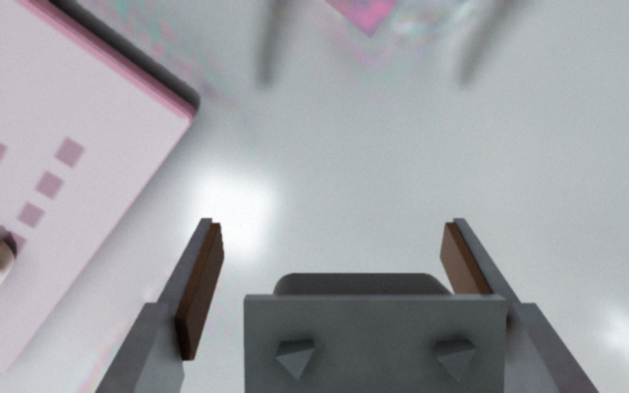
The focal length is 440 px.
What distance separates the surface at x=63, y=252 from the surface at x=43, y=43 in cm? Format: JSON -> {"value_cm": 10.2}
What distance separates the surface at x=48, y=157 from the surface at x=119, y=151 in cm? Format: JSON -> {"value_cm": 3.2}
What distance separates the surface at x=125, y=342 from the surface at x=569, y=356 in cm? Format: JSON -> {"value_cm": 9.4}
